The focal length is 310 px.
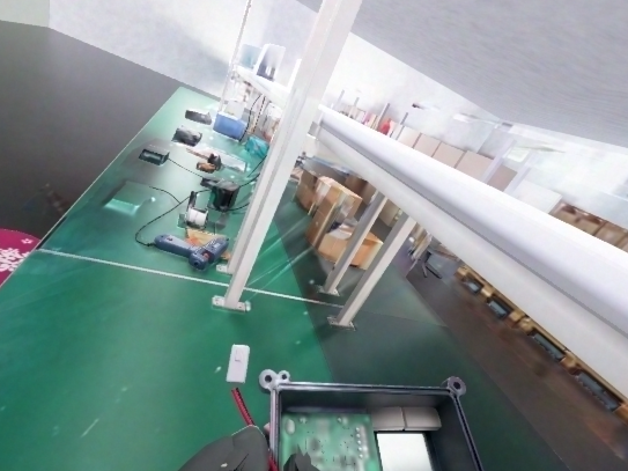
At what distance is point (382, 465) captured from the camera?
136mm

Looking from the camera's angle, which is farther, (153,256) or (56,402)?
(153,256)

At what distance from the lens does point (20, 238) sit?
99.2 centimetres

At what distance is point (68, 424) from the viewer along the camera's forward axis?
14.63 inches

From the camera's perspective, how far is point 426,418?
0.464ft

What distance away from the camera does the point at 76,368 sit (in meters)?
0.44

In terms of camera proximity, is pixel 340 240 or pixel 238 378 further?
pixel 340 240

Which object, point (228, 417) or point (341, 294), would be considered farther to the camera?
point (341, 294)

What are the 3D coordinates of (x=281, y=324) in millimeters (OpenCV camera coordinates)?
(-87, 227, 748)

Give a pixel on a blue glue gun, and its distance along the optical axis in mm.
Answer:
(216, 245), 855 mm

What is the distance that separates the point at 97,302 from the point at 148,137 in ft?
4.17

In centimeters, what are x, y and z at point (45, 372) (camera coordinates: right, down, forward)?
(-40.8, 20.8, 41.2)

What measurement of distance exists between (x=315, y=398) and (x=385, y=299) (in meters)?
1.03

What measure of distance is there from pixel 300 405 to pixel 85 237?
2.612 ft

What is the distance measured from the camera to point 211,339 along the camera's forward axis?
0.61 meters

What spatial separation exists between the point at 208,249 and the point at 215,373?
1.217 feet

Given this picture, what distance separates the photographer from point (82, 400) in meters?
0.40

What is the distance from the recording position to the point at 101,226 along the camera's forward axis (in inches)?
30.12
